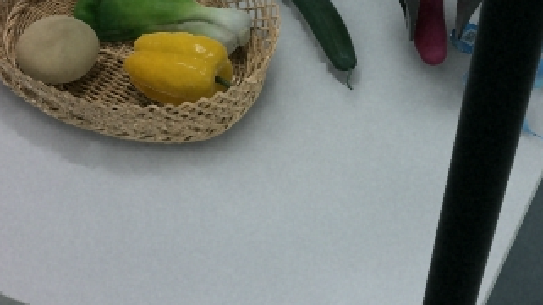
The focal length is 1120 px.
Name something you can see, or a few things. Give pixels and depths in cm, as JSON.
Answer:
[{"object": "beige round potato", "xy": [43, 49], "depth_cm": 105.0}, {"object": "wicker basket", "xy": [93, 97], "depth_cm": 107.3}, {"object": "dark green cucumber", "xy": [317, 9], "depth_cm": 112.3}]

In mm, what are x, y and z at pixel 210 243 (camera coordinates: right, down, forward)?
(-53, 78, 976)

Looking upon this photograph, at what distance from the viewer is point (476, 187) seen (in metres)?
0.628

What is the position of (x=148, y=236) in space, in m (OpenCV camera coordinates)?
(-0.107, 0.073, 0.980)

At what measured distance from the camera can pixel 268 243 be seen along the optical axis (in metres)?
0.976

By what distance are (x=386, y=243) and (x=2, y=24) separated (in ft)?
1.479

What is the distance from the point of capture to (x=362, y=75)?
43.55 inches

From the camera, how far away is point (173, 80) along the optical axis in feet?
3.329

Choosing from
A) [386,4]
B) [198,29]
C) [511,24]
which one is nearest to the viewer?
[511,24]

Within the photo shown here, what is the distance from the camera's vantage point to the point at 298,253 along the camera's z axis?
969 mm

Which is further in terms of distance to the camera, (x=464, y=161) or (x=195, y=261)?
(x=195, y=261)

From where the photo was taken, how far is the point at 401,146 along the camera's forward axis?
104.7 cm

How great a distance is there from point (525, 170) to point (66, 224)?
419 millimetres

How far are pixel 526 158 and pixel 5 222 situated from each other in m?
0.477

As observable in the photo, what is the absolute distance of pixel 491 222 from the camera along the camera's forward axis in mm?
658

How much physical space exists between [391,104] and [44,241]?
13.85 inches

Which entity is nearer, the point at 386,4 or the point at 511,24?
the point at 511,24

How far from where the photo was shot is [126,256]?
38.04 inches
